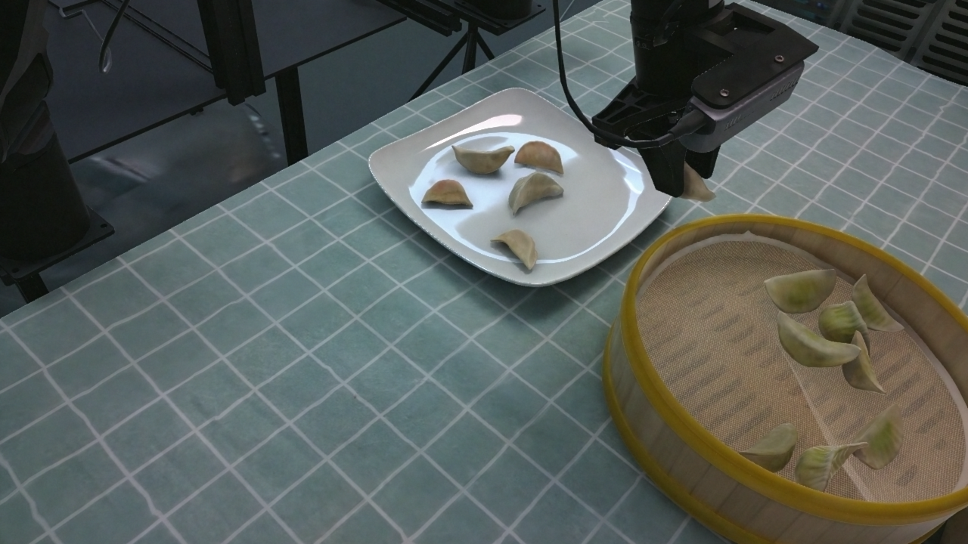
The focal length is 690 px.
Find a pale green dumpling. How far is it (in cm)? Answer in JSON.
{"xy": [874, 315], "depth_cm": 52.9}
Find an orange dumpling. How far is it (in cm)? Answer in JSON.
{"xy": [550, 161], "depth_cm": 67.5}
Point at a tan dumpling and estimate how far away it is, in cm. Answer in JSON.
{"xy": [522, 243], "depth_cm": 58.6}
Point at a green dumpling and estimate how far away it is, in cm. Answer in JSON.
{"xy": [882, 447], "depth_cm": 44.9}
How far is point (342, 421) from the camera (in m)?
0.475
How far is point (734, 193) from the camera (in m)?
0.693
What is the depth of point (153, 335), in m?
0.511
